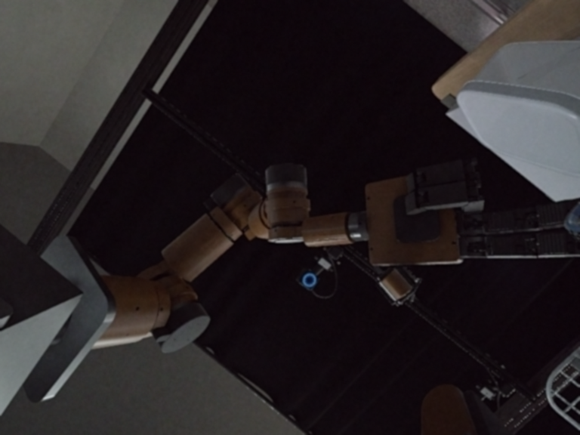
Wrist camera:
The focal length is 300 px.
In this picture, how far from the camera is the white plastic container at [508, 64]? 27 centimetres
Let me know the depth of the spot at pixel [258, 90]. 144 centimetres
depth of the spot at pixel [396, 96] 138 centimetres
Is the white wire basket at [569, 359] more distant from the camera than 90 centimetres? no
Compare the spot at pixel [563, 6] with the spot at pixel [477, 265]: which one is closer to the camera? the spot at pixel [563, 6]
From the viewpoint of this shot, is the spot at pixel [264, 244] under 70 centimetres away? no
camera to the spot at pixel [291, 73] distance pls 143 centimetres
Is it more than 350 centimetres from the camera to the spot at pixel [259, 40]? no
